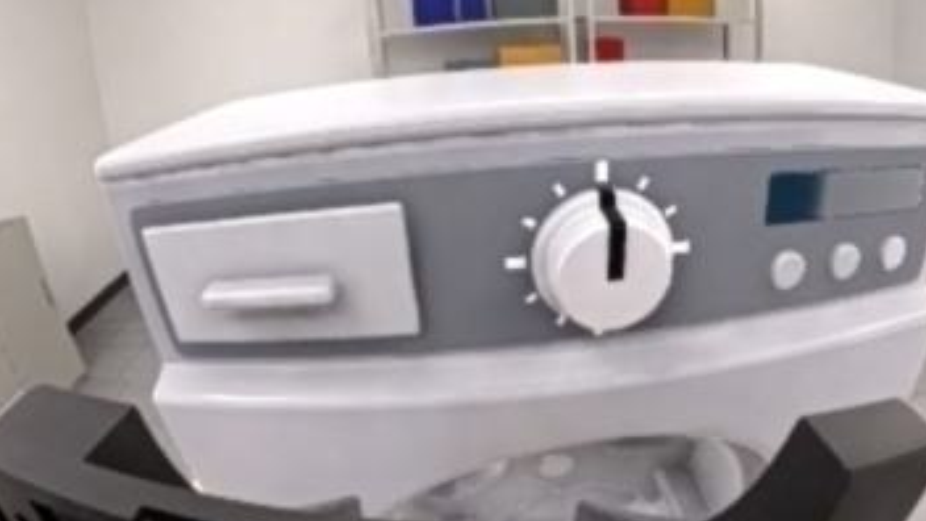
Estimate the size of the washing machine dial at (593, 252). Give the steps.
True size ≈ 4.5 cm
Opposite edges: (541, 226), (667, 289)
Apparent size = √((667 − 541)² + (289 − 226)²) = 141 px
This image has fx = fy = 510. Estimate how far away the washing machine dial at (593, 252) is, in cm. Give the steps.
Distance from the camera = focal length × true size / apparent size = 510 × 4.5 / 141 = 16.3 cm
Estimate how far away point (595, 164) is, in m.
0.156
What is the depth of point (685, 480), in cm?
32.0
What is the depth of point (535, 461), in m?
0.326
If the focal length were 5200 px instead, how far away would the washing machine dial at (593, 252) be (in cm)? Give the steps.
Distance from the camera = focal length × true size / apparent size = 5200 × 4.5 / 141 = 166.0 cm
